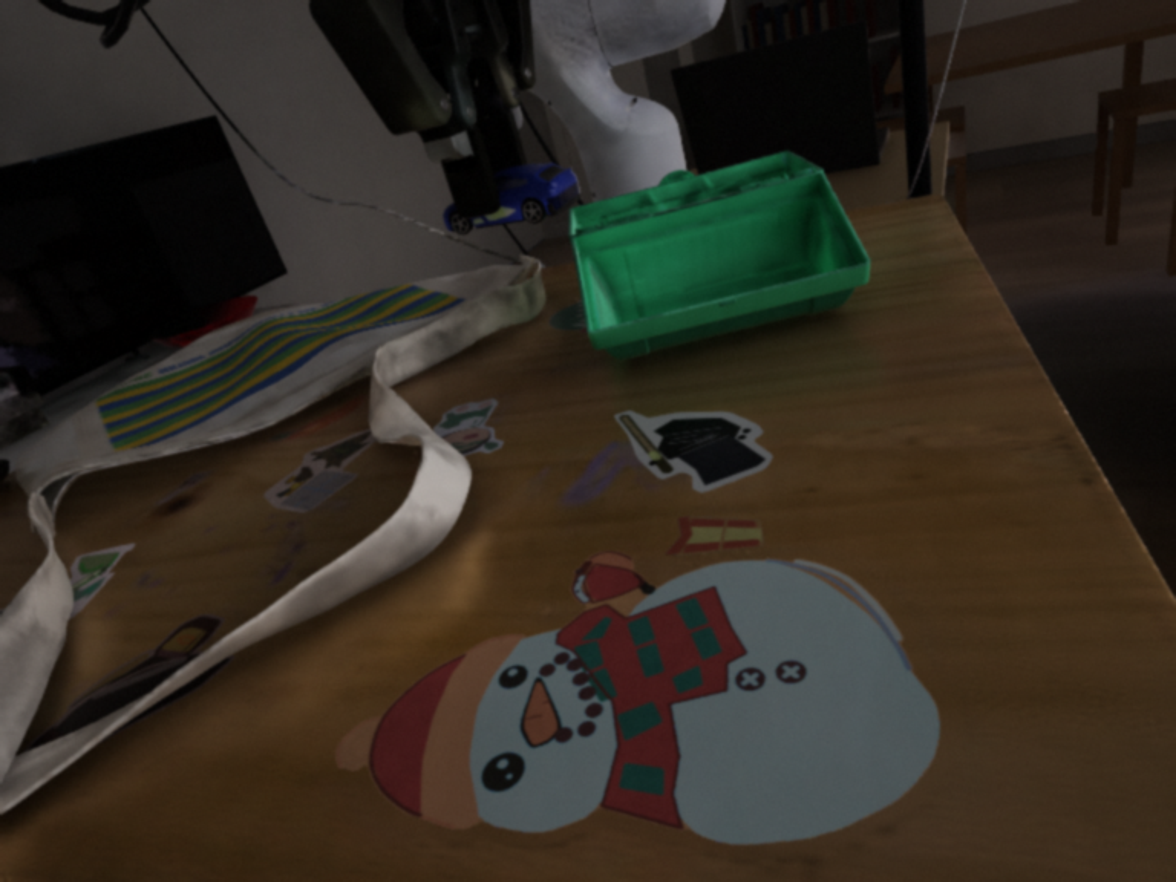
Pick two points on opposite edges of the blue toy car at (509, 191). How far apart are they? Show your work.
Physical span ~ 2.6 cm
Edges: (506, 168), (514, 223)
Apparent span = sqrt((514 - 506)**2 + (223 - 168)**2) = 56 px
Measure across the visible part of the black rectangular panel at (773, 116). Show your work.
Physical span ~ 35.6 cm
Edges: (689, 138), (872, 91)
Apparent span = sqrt((872 - 689)**2 + (138 - 91)**2) = 189 px
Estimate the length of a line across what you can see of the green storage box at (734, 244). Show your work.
Physical span ~ 14.0 cm
Edges: (578, 282), (847, 217)
Apparent span = sqrt((847 - 578)**2 + (282 - 217)**2) = 277 px
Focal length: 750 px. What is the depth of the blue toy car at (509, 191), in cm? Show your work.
Distance = focal length * physical span / apparent span = 750 * 2.6 / 56 = 34.8 cm
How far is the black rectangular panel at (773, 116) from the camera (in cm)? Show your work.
Distance = focal length * physical span / apparent span = 750 * 35.6 / 189 = 141.3 cm
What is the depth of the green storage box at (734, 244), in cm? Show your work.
Distance = focal length * physical span / apparent span = 750 * 14.0 / 277 = 37.9 cm
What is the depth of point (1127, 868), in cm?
13.6
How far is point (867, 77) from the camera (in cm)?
136.2
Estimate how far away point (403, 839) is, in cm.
18.0
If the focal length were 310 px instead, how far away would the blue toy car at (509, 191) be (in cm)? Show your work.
Distance = focal length * physical span / apparent span = 310 * 2.6 / 56 = 14.4 cm
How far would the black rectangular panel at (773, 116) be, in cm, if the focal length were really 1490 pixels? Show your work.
Distance = focal length * physical span / apparent span = 1490 * 35.6 / 189 = 280.7 cm
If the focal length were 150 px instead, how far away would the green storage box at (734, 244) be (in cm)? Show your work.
Distance = focal length * physical span / apparent span = 150 * 14.0 / 277 = 7.6 cm
